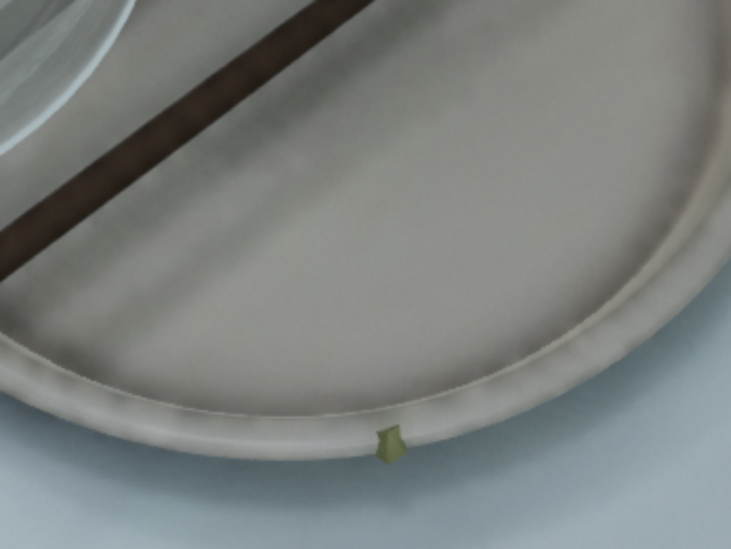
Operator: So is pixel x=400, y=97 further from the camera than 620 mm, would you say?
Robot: Yes
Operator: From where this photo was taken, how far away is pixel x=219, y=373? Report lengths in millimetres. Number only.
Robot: 900
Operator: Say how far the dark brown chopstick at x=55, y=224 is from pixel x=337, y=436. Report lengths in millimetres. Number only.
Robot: 61
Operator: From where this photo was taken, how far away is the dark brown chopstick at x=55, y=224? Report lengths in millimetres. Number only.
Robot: 874
